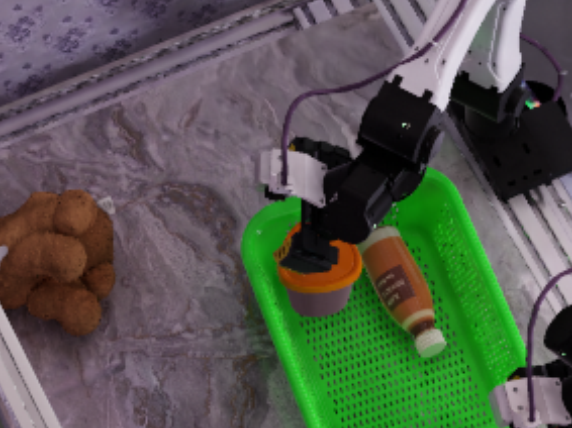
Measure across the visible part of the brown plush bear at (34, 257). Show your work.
True span ≈ 14.4 cm
Edge pixels: (34, 191), (34, 316)
Apparent span = 316 - 191 = 125 px
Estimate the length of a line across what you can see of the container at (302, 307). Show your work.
True span ≈ 6.7 cm
Edge pixels: (289, 302), (347, 299)
Apparent span = sqrt((347 - 289)^2 + (302 - 299)^2) = 58 px
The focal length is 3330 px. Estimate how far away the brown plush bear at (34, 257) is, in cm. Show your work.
Depth = focal length * true span / apparent span = 3330 * 14.4 / 125 = 383.6 cm
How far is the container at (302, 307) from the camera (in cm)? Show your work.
Depth = focal length * true span / apparent span = 3330 * 6.7 / 58 = 384.7 cm
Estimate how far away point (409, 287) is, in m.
3.864
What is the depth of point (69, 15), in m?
4.001
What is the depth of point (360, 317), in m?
3.903
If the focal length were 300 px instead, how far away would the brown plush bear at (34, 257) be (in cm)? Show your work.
Depth = focal length * true span / apparent span = 300 * 14.4 / 125 = 34.6 cm
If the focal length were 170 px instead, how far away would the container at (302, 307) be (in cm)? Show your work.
Depth = focal length * true span / apparent span = 170 * 6.7 / 58 = 19.6 cm
